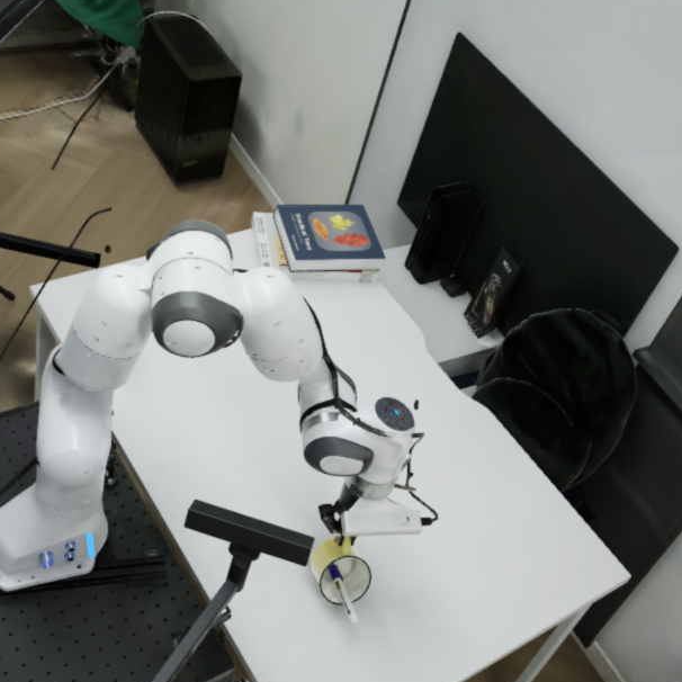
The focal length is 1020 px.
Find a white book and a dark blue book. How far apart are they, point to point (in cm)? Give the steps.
White book: at (266, 223), depth ~ 258.6 cm
Dark blue book: at (353, 241), depth ~ 253.8 cm
Gap across the image ~ 22.6 cm
Depth gap = 258.6 - 253.8 = 4.8 cm
Distance = sqrt(gap across the image**2 + depth gap**2) = sqrt(22.6**2 + 4.8**2) = 23.1 cm
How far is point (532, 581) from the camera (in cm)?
202.4
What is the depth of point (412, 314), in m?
2.774
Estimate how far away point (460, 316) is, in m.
2.810
